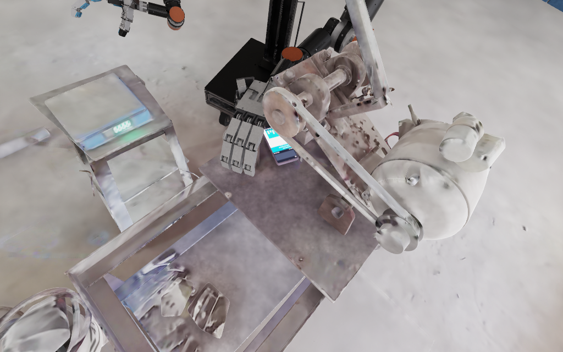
Operator: How far off is the surface at (10, 336) from whoever took this picture?
Robot: 64.9 centimeters
Operator: How far is the digital weighing scale seen at (104, 106) from where the picture was taken?
Robot: 96.0 centimeters
Operator: What's the distance to the surface at (106, 175) from the camera position?
Robot: 102.1 centimeters
Operator: how far the digital weighing scale seen at (104, 106) from the surface at (422, 132)
Robot: 97.1 centimeters
